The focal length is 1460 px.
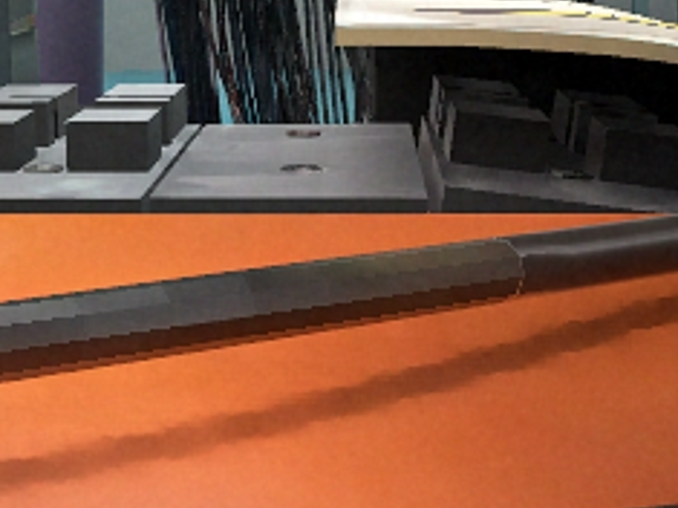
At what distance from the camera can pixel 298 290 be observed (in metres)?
0.077

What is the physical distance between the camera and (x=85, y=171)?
143 mm

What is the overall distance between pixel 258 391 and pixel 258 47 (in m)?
0.715

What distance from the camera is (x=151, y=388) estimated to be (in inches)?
3.28

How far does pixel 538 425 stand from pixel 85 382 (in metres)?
0.026

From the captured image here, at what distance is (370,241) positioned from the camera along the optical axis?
0.119 meters

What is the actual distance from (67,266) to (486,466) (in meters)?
0.047

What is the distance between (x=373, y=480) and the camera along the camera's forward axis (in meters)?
0.071

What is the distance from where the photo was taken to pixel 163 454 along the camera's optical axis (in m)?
0.074

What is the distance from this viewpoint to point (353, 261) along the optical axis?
81 millimetres

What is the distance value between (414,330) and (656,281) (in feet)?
0.070

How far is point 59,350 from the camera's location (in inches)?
2.74

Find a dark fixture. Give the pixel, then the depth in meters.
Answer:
(10,165), 0.143 meters

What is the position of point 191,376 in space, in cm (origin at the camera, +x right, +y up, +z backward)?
(-0.9, -0.7, -8.5)

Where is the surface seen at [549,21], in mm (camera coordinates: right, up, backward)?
(19, 21, -137)
